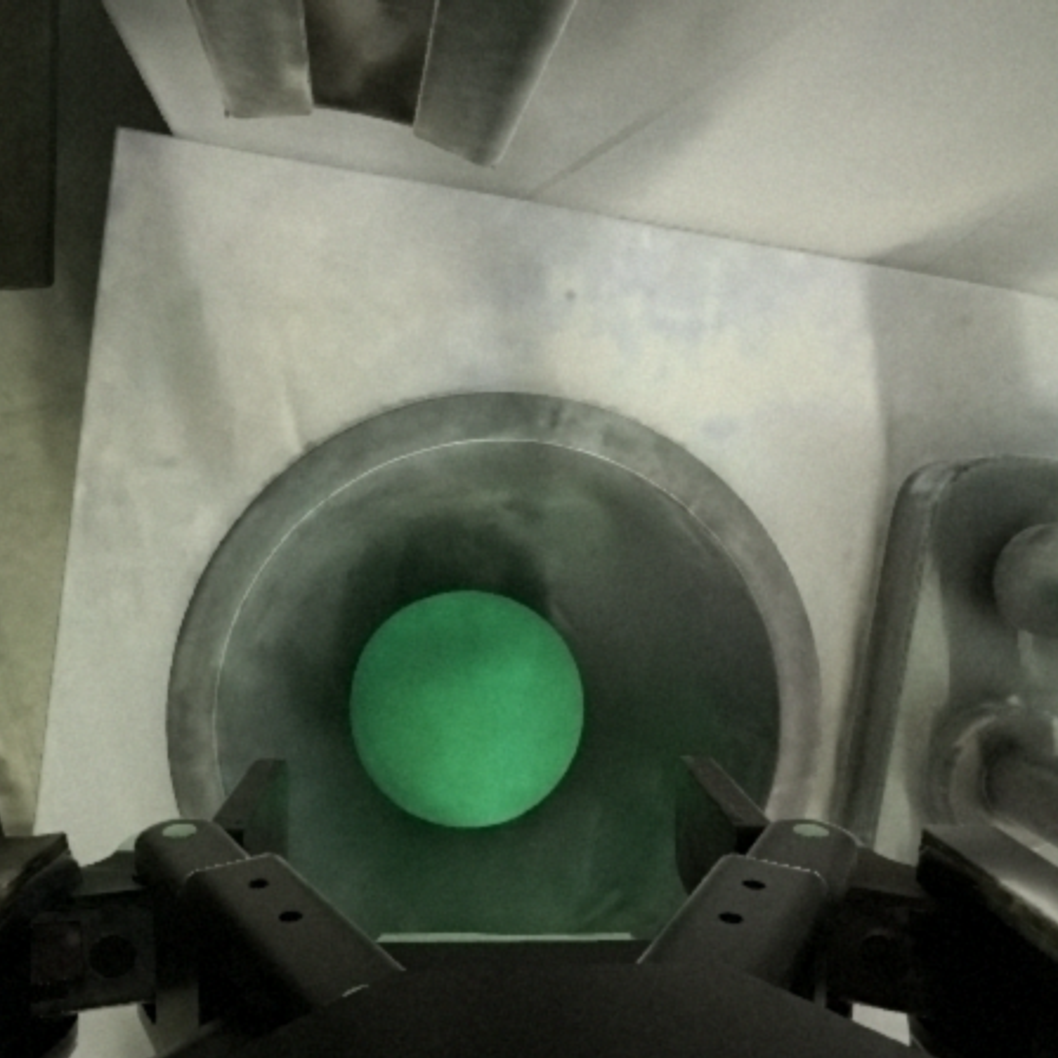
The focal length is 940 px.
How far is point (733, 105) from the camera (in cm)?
16.1
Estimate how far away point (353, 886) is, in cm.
26.0
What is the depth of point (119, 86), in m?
1.032
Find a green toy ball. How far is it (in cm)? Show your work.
Pixel: (459, 730)
Endpoints: (466, 590), (466, 825)
Size in pixels = 825 - 590 = 235 px
Real size: about 6.2 cm
Distance = focal length * real size / size in pixels = 940 * 6.2 / 235 = 24.8 cm
